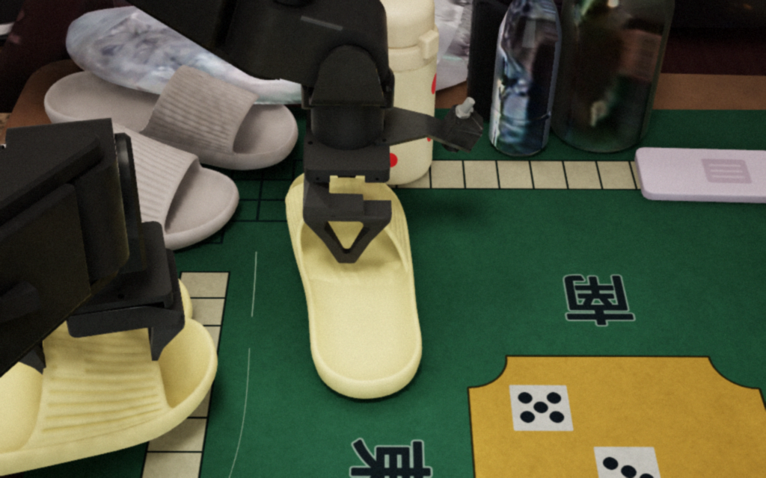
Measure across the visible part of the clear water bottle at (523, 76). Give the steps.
Actual span ~ 5.7 cm
Edges: (494, 74), (556, 80)
Span in the image = sqrt((556 - 494)**2 + (80 - 74)**2) = 62 px
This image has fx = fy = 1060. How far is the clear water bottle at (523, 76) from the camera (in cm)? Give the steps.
Depth = focal length * actual span / span in the image = 1060 * 5.7 / 62 = 97.5 cm
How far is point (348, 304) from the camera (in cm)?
85.8
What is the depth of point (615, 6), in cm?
92.0
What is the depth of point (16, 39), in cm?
118.6
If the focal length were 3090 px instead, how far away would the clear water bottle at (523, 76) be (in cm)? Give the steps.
Depth = focal length * actual span / span in the image = 3090 * 5.7 / 62 = 284.1 cm
